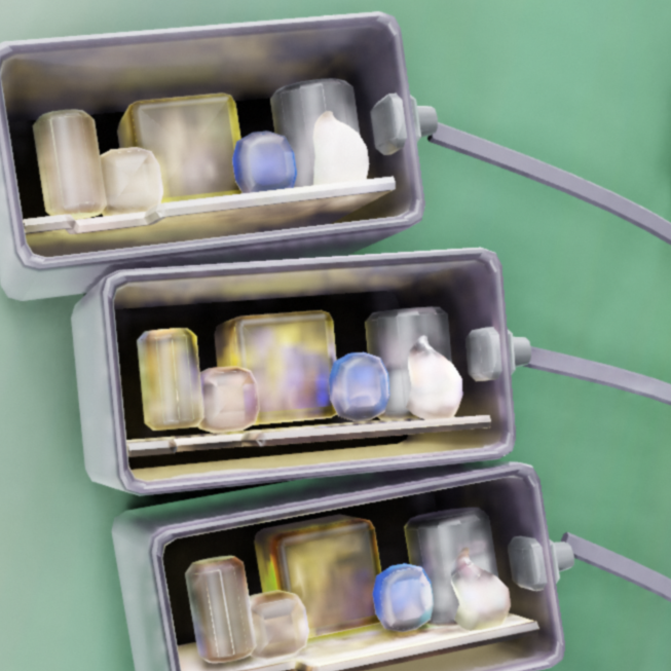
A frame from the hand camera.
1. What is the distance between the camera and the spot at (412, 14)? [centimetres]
22cm
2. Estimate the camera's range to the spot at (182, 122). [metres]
0.19m
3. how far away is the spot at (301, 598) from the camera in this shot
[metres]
0.19m
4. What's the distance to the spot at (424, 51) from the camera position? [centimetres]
22cm
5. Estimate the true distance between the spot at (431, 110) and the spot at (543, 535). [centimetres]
5cm
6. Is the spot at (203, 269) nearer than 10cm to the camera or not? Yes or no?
no
